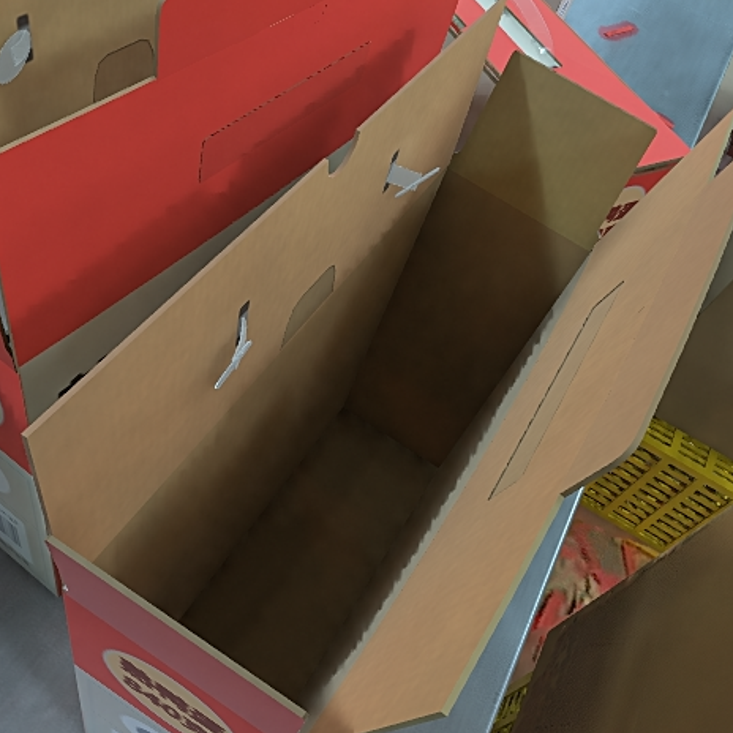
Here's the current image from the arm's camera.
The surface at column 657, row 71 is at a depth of 1003 millimetres.
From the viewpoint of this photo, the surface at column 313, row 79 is 315 millimetres away.
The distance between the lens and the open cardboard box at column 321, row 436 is 542 millimetres.
